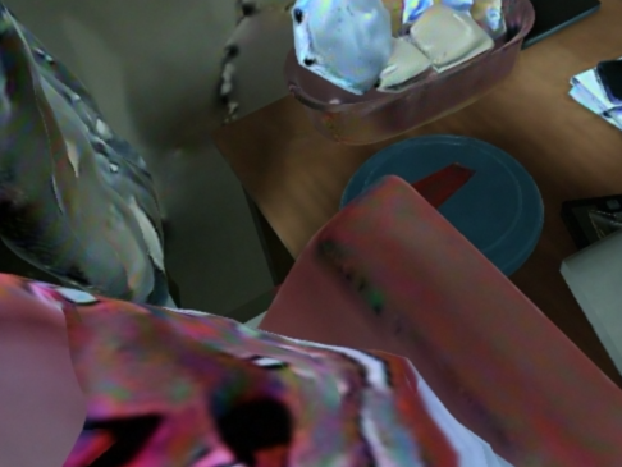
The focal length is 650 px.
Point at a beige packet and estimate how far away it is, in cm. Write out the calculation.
Location: (456, 40)
Edge pixels: (419, 12), (468, 61)
Apparent size = sqrt((468 - 419)^2 + (61 - 12)^2) = 69 px
Actual size: about 8.3 cm
Distance from the camera = focal length * actual size / apparent size = 650 * 8.3 / 69 = 78.2 cm
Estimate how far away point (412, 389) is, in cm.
14.5
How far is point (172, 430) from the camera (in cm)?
12.4
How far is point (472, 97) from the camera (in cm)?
80.4
